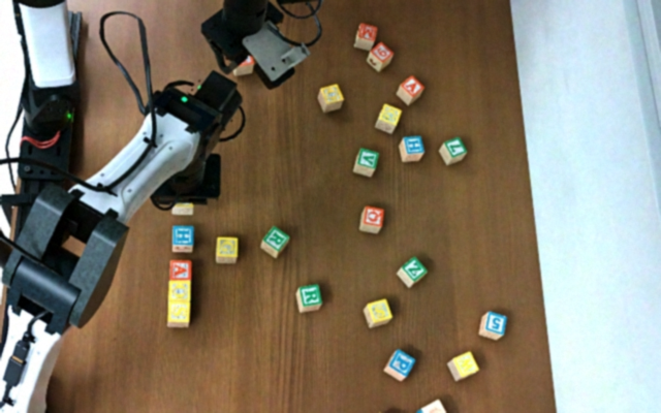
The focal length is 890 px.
What depth does the camera see point (533, 21) at in feet? Answer: About 4.9 ft.
Judging from the image, how far is the yellow block at (459, 369) from the wooden block at (497, 324) in feet? Answer: About 0.3 ft.
At what distance from the camera does the yellow block at (459, 369) appear in feet? Answer: About 4.3 ft.
What's the difference between how far point (465, 28) is and how far point (615, 132) is from the camera in feet? Answer: About 1.2 ft.
Is point (455, 126) nearer to the point the photo was taken from than point (324, 409)? (Y/N) Answer: N.
Kindly provide the distance between point (533, 21) and point (324, 409). (Unit: feet) Answer: About 2.4 ft.
Tell me the distance between the camera and the wooden block at (497, 324). (Unit: feet) Answer: About 4.4 ft.
Estimate depth: point (475, 323). (Unit: feet) Answer: About 4.5 ft.
